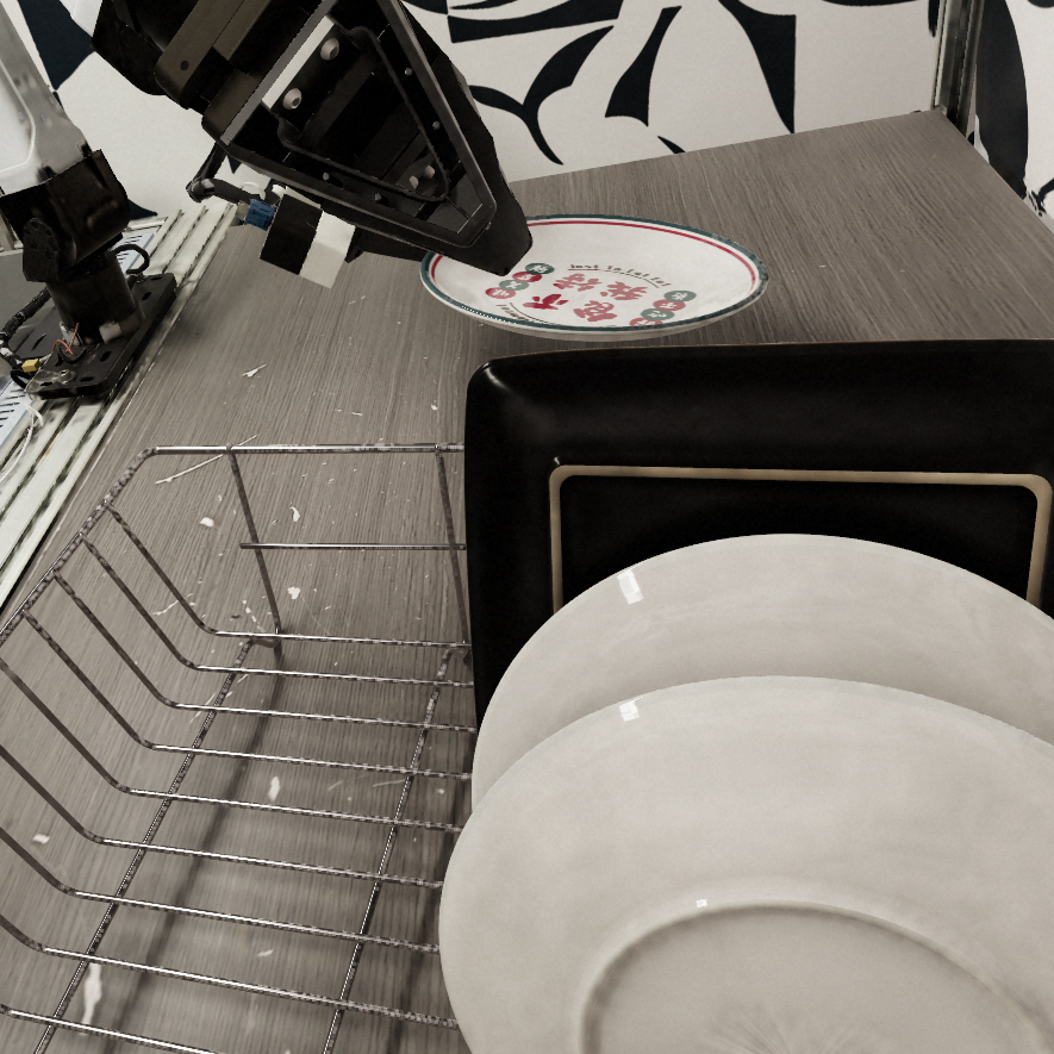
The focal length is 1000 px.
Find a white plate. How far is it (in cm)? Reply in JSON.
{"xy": [580, 256], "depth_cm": 65.5}
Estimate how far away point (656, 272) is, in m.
0.630
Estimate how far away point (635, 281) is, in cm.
61.8
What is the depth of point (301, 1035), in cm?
38.3
